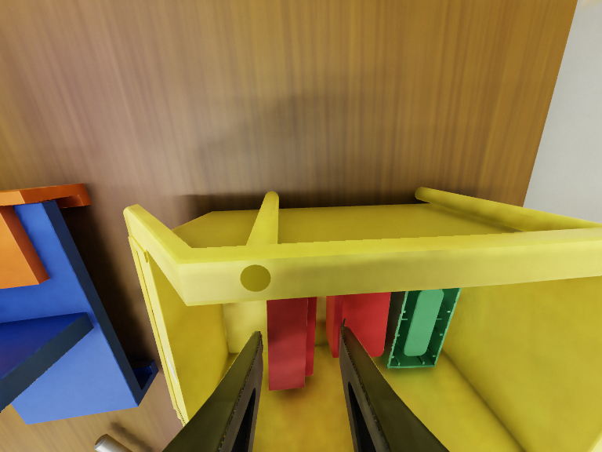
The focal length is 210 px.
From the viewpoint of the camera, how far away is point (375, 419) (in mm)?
52

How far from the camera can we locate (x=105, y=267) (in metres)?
0.117

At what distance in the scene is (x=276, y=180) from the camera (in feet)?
0.366

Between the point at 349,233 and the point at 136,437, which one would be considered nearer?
the point at 349,233

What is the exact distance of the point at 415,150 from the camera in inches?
4.48

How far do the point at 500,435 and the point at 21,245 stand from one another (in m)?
0.224

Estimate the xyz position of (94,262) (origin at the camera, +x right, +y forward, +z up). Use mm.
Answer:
(-114, 116, -20)

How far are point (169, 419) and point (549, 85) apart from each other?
32.1cm

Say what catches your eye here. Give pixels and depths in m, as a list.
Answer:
- long red block (294, 322): 0.097 m

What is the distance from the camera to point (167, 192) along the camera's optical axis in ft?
0.355

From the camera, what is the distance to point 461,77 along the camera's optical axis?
105 millimetres

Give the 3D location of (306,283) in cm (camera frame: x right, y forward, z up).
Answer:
(0.1, 4.0, -1.1)

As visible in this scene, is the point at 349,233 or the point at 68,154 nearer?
the point at 349,233

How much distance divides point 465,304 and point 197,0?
199mm

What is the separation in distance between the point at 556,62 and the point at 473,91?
0.149 ft

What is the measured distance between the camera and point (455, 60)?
0.103 m

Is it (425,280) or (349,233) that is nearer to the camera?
(425,280)

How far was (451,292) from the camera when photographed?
4.49 inches
